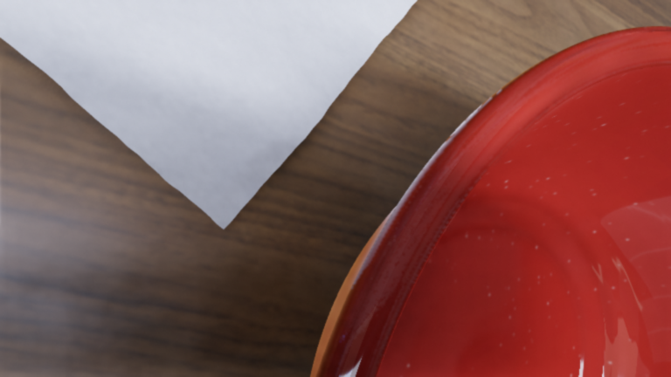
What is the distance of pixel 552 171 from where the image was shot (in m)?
0.141

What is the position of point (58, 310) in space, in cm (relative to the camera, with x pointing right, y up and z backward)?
(-9.0, -3.9, -16.5)

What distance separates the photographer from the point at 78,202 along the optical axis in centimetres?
16.8

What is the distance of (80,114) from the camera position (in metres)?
0.168

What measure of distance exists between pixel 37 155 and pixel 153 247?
1.85 inches

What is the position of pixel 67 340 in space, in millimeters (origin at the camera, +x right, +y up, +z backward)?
(-87, -50, -166)

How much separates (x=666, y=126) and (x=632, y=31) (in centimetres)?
4.5

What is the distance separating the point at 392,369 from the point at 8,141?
5.30 inches

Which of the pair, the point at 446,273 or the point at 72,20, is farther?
the point at 72,20

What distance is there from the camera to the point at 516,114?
0.242 feet

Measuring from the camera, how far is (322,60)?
0.671ft

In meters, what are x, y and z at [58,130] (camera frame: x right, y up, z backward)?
(-0.089, 0.019, -0.165)

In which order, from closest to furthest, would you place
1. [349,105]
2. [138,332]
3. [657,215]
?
[657,215]
[138,332]
[349,105]

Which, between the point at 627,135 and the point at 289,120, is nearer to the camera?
the point at 627,135

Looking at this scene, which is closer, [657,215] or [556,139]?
[556,139]

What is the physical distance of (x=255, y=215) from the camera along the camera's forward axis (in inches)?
7.69

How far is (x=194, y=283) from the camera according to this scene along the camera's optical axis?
0.185 meters

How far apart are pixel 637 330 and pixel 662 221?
40mm

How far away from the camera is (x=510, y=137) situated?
74mm

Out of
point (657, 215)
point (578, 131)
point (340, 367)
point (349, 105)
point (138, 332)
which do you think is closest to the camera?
point (340, 367)

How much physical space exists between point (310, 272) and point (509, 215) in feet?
0.287

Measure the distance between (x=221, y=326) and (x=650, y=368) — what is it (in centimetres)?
14.5

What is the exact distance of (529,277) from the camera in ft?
0.509
